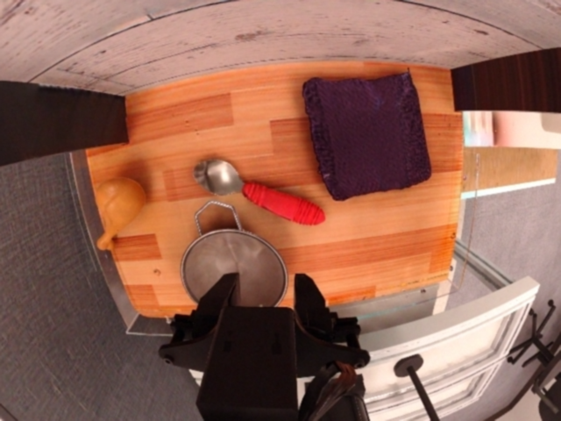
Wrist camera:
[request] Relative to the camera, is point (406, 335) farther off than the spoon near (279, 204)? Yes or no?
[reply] Yes
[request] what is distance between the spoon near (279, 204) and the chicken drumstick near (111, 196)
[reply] 145 millimetres
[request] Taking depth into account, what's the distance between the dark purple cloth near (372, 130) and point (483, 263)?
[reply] 526 millimetres
